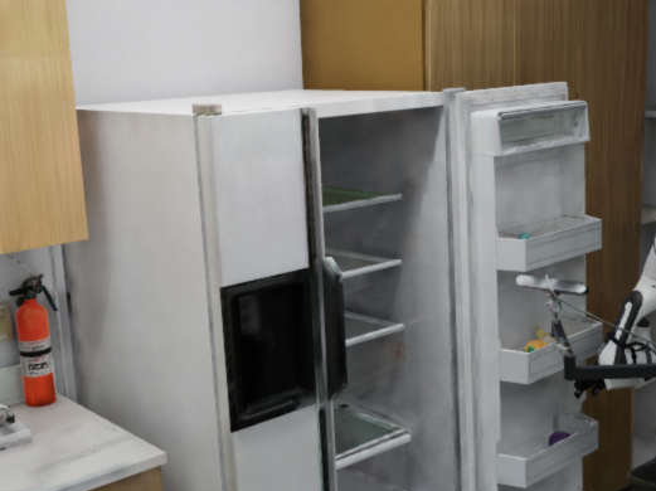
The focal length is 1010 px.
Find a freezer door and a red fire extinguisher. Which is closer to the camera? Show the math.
Freezer door: pixel (273, 416), depth ≈ 248.4 cm
Red fire extinguisher: pixel (37, 315), depth ≈ 274.7 cm
Depths: 248.4 < 274.7
Closer: freezer door
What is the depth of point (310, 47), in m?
3.330
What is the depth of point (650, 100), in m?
4.100
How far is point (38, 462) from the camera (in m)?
2.441
